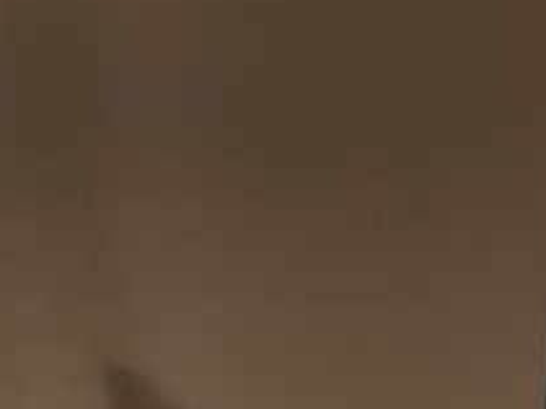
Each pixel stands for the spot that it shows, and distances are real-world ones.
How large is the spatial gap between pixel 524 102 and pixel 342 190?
22mm

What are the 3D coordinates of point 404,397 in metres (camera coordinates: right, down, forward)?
(0.013, 0.019, 0.103)

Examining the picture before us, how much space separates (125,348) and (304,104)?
0.048 metres

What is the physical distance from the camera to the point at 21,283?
0.144 metres

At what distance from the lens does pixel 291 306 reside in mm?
110

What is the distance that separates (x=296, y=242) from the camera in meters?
0.106

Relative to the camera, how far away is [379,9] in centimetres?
8.9

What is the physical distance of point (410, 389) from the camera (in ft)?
0.335

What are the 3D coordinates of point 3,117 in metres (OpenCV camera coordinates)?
(-0.032, -0.010, 0.133)

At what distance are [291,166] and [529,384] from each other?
0.030 m

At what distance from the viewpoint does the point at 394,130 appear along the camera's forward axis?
9.3 centimetres

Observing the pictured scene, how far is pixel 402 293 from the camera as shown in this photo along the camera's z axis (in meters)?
0.099

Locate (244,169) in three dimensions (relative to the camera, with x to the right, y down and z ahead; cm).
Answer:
(-0.3, -0.3, 10.7)

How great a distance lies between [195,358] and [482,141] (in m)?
0.051

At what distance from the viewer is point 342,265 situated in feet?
0.336

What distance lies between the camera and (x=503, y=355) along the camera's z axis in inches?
3.66
